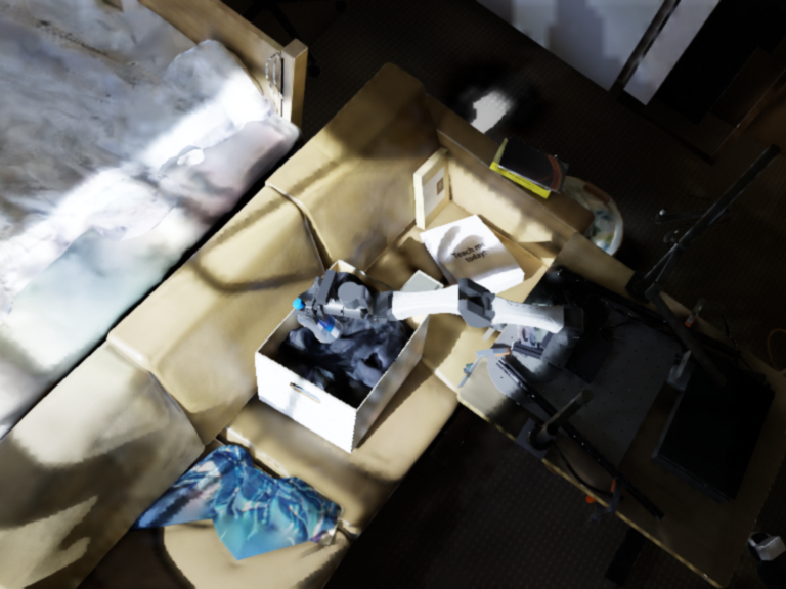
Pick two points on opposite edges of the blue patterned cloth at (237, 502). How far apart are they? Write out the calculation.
Physical size ≈ 45.2 cm
Edge pixels: (171, 485), (335, 528)
Size in pixels = √((335 − 171)² + (528 − 485)²) = 170 px
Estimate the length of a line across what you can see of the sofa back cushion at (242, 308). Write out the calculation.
Physical size ≈ 56.0 cm
Edge pixels: (161, 385), (314, 241)
Size in pixels = √((314 − 161)² + (385 − 241)²) = 210 px
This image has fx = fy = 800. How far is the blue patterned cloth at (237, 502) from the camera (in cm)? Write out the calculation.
Depth = focal length × physical size ÷ size in pixels = 800 × 45.2 ÷ 170 = 212.7 cm
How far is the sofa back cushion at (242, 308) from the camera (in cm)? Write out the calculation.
Depth = focal length × physical size ÷ size in pixels = 800 × 56.0 ÷ 210 = 213.3 cm
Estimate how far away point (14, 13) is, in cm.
232.2
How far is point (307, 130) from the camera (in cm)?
327.6
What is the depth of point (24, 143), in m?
2.174
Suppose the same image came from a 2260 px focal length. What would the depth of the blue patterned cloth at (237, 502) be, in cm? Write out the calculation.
Depth = focal length × physical size ÷ size in pixels = 2260 × 45.2 ÷ 170 = 600.9 cm
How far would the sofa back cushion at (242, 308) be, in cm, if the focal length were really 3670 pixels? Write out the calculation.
Depth = focal length × physical size ÷ size in pixels = 3670 × 56.0 ÷ 210 = 978.7 cm
